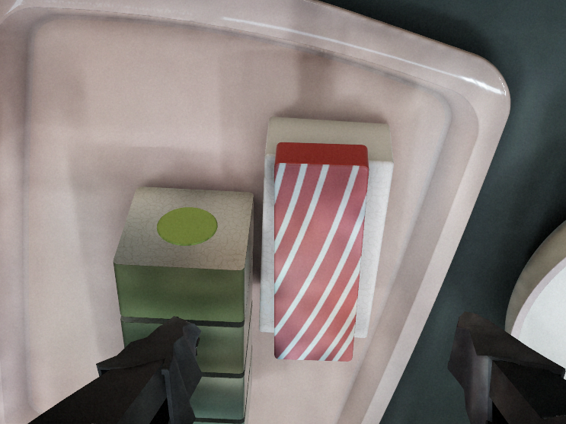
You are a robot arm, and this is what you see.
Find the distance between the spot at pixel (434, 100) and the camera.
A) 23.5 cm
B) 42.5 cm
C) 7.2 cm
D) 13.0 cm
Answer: A
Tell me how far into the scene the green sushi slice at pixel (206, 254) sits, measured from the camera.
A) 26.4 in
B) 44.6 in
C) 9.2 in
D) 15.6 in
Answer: C
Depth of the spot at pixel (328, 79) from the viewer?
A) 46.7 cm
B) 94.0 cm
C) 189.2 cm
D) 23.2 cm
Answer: D
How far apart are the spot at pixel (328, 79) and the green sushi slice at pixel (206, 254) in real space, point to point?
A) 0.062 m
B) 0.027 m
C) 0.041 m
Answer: A
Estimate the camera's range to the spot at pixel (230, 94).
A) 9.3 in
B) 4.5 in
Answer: A
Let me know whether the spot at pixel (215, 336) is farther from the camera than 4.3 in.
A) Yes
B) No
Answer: A
